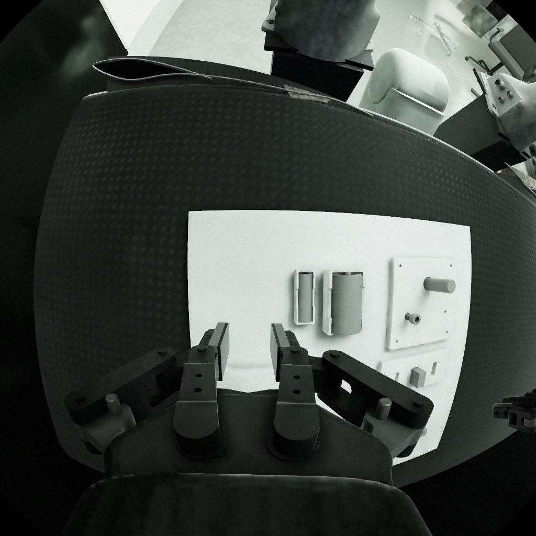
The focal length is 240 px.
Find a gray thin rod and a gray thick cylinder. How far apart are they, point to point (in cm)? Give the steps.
Gray thin rod: pixel (304, 296), depth ≈ 23.4 cm
Gray thick cylinder: pixel (349, 286), depth ≈ 21.9 cm
Difference in the image plane ≈ 4.2 cm
Depth difference = 23.4 - 21.9 = 1.5 cm
Straight-line distance = √(difference in the image plane² + depth difference²) = √(4.2² + 1.5²) = 4.5 cm
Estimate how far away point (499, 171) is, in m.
1.010
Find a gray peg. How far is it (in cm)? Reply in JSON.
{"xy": [442, 283], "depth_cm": 21.9}
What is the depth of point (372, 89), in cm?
38.0
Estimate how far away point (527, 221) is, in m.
0.292
